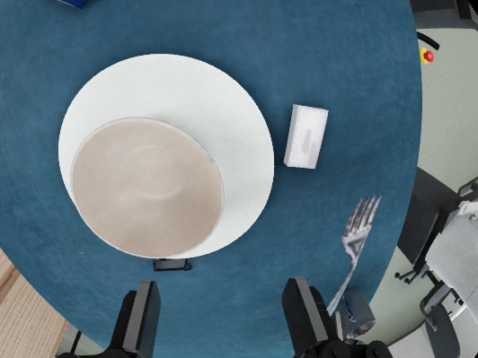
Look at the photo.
Operator: how far left right up down to get on the cream bowl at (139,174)
(in cm) Leave out the unit. Use signs: + is left and down.
Robot: [+7.1, -1.0]
Operator: how far the small white box at (300,134) from gripper fingers
(in cm) Leave out the unit.
Robot: 14.8
Operator: nearest to the jaws — the spot at pixel (286,134) or the silver fork?
Robot: silver fork
Operator: how do i move the hand so it points straight at the spot at pixel (402,162), left/right and up/down
(in cm) Leave out the unit. Count left and down as positive.
Robot: [-24.1, -2.5]
Operator: What is the remaining forward travel for the fingers to reach the cream bowl? (in cm) Leave out the unit.
Robot: 11.9
